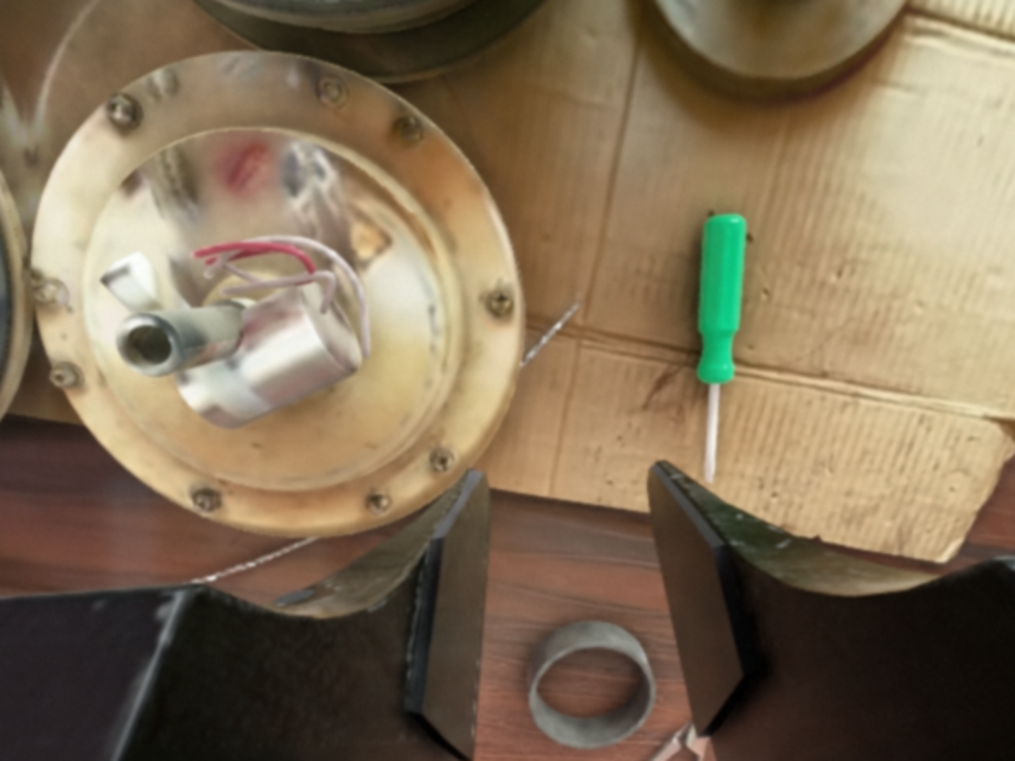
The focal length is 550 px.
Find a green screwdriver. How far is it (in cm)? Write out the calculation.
Location: (716, 313)
Edges: (711, 482), (725, 214)
Span in the image = sqrt((725 - 711)**2 + (482 - 214)**2) = 268 px
True span ~ 12.5 cm
Depth = focal length * true span / span in the image = 550 * 12.5 / 268 = 25.7 cm
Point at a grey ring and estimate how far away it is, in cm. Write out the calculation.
Location: (600, 729)
Edges: (527, 684), (655, 684)
Span in the image = 655 - 527 = 128 px
True span ~ 7.0 cm
Depth = focal length * true span / span in the image = 550 * 7.0 / 128 = 30.1 cm
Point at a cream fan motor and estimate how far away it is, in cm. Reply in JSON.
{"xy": [357, 284], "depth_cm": 15.4}
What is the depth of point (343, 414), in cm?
20.1
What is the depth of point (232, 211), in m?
0.180
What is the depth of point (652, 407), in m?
0.276
